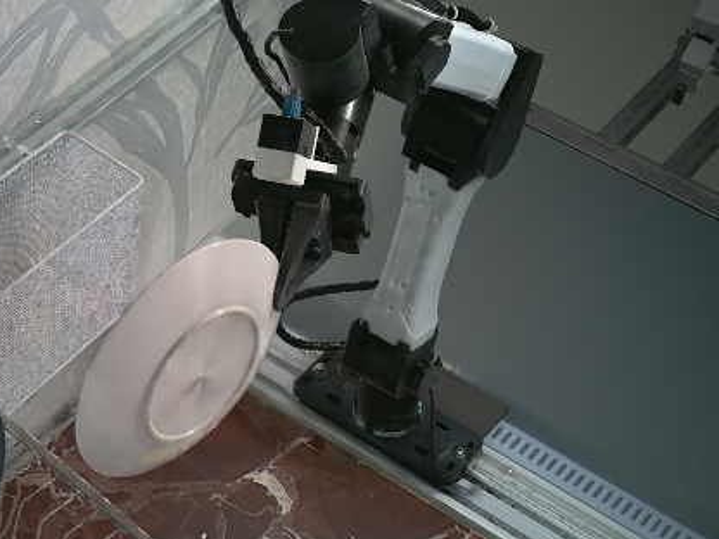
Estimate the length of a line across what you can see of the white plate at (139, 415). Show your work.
Real size ≈ 20.0 cm
Edges: (95, 470), (263, 245)
Size in the image = √((263 - 95)² + (470 - 245)²) = 281 px
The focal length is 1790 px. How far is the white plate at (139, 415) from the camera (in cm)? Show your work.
Depth = focal length × real size / size in the image = 1790 × 20.0 / 281 = 127.4 cm
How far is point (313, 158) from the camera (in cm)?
133.0
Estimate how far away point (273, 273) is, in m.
1.299
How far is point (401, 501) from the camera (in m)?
1.816
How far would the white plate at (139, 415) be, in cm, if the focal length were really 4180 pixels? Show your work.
Depth = focal length × real size / size in the image = 4180 × 20.0 / 281 = 297.5 cm
